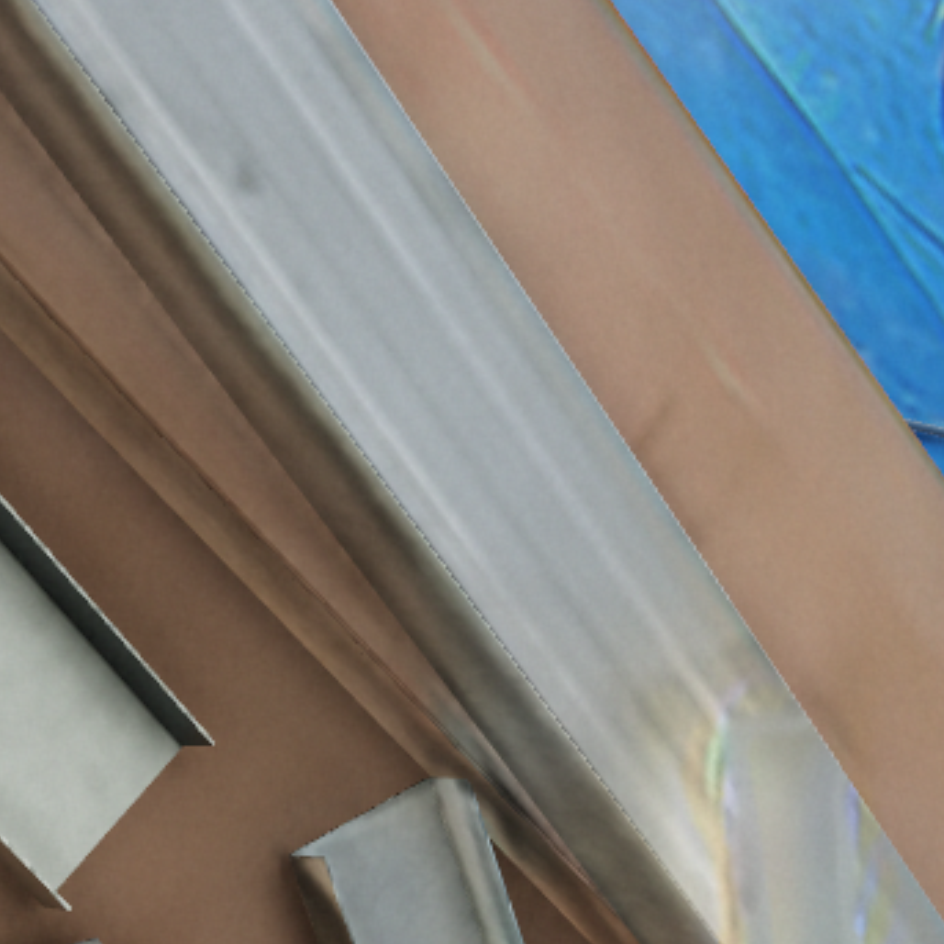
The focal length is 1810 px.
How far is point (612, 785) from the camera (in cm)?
30.9
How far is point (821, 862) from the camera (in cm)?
34.1
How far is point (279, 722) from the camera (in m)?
0.316
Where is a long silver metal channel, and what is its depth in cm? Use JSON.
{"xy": [383, 430], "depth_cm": 28.7}
